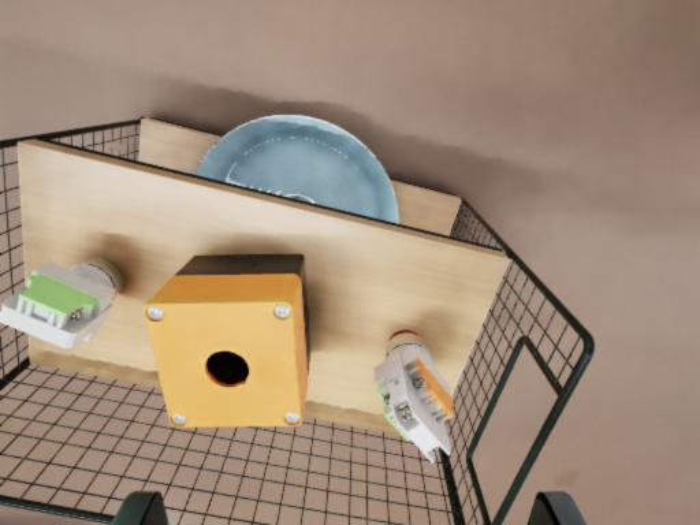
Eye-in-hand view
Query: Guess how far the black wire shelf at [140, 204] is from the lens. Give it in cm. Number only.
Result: 25
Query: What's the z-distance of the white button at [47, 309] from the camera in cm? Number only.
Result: 20
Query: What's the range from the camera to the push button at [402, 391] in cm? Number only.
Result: 21
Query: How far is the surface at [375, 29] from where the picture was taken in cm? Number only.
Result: 35
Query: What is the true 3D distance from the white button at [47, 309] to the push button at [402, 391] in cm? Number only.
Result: 18
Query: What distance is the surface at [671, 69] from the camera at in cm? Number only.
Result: 36
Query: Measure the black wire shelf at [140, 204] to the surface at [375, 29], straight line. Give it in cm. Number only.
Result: 24
